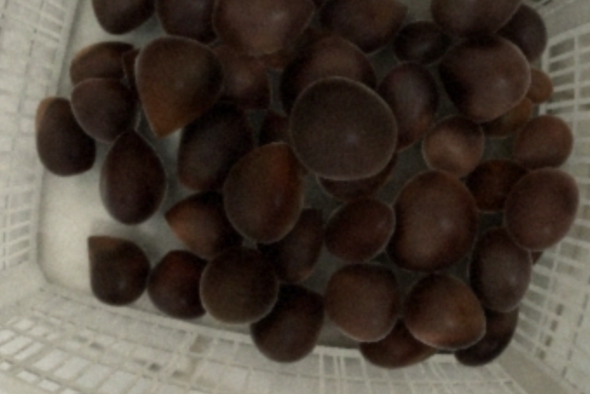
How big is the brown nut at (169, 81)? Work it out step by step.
Physical span ≈ 4.9 cm
Endpoints: (140, 101), (214, 52)
Span in pixels = sqrt((214 - 140)^2 + (101 - 52)^2) = 89 px
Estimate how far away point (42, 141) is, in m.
0.246
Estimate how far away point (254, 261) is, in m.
0.214
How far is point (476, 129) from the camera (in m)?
0.230
